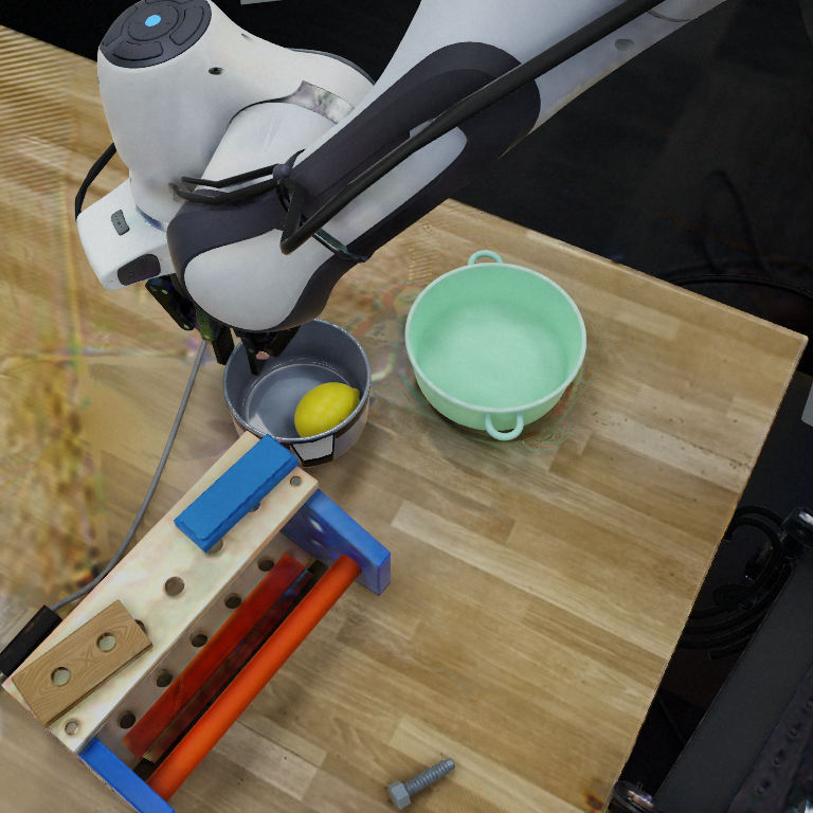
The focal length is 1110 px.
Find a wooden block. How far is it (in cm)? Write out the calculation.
Pixel: (34, 686)
Opposite edges: (27, 704), (136, 621)
Size in pixels = sqrt((136 - 27)^2 + (704 - 621)^2) = 137 px
Actual size ≈ 8.7 cm
Distance from the camera = focal length * actual size / size in pixels = 1110 * 8.7 / 137 = 70.5 cm
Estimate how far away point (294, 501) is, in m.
0.801
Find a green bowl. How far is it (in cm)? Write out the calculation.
Pixel: (468, 368)
Opposite edges: (421, 292), (562, 394)
Size in pixels = sqrt((562 - 421)^2 + (394 - 292)^2) = 174 px
Actual size ≈ 15.6 cm
Distance from the camera = focal length * actual size / size in pixels = 1110 * 15.6 / 174 = 99.5 cm
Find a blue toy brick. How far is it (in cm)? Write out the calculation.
Pixel: (244, 474)
Opposite edges: (188, 537), (284, 446)
Size in pixels = sqrt((284 - 188)^2 + (537 - 446)^2) = 132 px
Actual size ≈ 9.5 cm
Distance from the camera = focal length * actual size / size in pixels = 1110 * 9.5 / 132 = 79.9 cm
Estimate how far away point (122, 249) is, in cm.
75.1
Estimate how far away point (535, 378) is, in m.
0.983
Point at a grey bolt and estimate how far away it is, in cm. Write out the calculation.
Pixel: (410, 789)
Opposite edges: (391, 799), (452, 760)
Size in pixels = sqrt((452 - 391)^2 + (799 - 760)^2) = 72 px
Actual size ≈ 5.3 cm
Distance from the camera = focal length * actual size / size in pixels = 1110 * 5.3 / 72 = 81.7 cm
